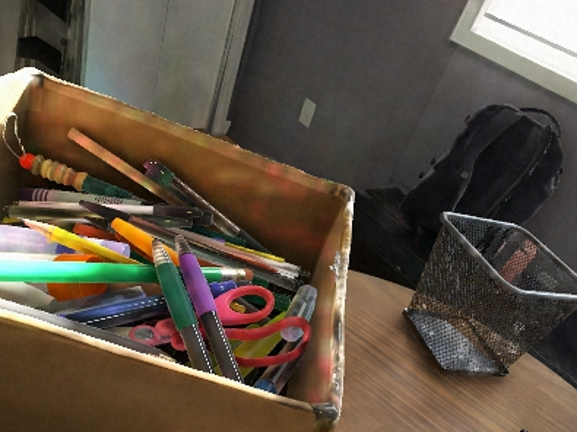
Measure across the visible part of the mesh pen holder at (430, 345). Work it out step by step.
Actual size ≈ 13.0 cm
Edge pixels: (419, 340), (538, 240)
Apparent size = √((538 − 419)² + (340 − 240)²) = 155 px
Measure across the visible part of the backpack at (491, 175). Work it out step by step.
Actual size ≈ 37.6 cm
Edge pixels: (453, 144), (535, 212)
Apparent size = √((535 − 453)² + (212 − 144)²) = 107 px
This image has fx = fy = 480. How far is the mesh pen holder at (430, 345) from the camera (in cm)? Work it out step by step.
Depth = focal length × actual size ÷ apparent size = 480 × 13.0 ÷ 155 = 40.3 cm
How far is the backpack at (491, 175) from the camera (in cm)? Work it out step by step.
Depth = focal length × actual size ÷ apparent size = 480 × 37.6 ÷ 107 = 168.7 cm
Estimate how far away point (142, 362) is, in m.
0.162
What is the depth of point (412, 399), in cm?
34.5
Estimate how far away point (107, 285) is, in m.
0.275
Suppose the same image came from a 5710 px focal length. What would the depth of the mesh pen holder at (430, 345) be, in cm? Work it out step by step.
Depth = focal length × actual size ÷ apparent size = 5710 × 13.0 ÷ 155 = 478.9 cm
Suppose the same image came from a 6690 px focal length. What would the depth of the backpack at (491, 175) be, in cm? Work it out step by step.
Depth = focal length × actual size ÷ apparent size = 6690 × 37.6 ÷ 107 = 2350.9 cm
